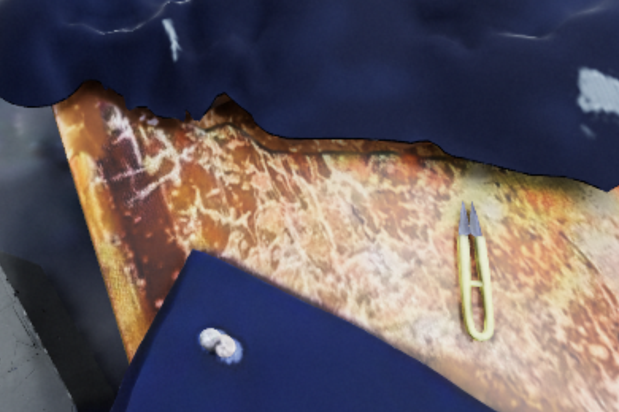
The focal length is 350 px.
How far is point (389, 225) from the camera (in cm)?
28.1
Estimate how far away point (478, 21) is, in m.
0.26
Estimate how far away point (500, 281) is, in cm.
26.8
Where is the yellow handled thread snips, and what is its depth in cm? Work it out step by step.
Position in the image: (481, 251)
Opposite edges: (469, 223), (481, 341)
Span in pixels = sqrt((481 - 469)^2 + (341 - 223)^2) = 119 px
True span ≈ 8.9 cm
Distance = focal length * true span / span in pixels = 350 * 8.9 / 119 = 26.2 cm
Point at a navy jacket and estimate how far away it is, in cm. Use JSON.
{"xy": [454, 21], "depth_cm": 25.9}
